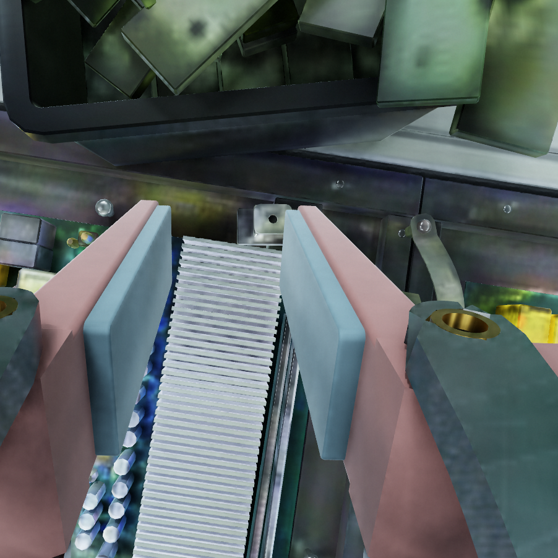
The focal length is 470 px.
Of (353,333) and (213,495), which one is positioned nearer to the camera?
(353,333)

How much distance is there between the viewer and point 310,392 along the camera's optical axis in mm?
71

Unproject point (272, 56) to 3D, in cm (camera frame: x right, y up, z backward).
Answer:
(-0.3, 8.6, -18.3)

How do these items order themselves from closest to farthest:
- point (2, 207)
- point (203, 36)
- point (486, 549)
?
point (486, 549)
point (203, 36)
point (2, 207)

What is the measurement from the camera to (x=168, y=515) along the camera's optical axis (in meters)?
0.192

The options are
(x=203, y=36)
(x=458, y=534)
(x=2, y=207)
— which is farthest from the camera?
(x=2, y=207)

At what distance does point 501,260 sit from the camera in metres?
0.261

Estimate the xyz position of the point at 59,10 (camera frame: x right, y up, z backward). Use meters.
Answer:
(-0.083, 0.101, -0.171)

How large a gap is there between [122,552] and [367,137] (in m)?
0.237

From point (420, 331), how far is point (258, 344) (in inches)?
6.34

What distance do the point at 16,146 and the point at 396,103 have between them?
0.593 feet

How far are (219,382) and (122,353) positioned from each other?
14.4cm

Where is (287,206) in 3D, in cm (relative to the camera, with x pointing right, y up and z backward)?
(0.3, 2.9, -19.4)

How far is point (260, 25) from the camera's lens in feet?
0.516

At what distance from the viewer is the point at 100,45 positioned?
0.154 meters

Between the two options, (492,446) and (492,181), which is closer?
(492,446)

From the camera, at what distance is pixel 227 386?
203 mm

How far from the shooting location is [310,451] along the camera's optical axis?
0.240m

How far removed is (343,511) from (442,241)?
14.9 cm

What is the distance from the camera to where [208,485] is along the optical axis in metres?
0.194

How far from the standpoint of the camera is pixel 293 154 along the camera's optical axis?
0.244 m

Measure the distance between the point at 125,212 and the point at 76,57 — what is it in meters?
0.077

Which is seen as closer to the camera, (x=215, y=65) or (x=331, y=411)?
(x=331, y=411)
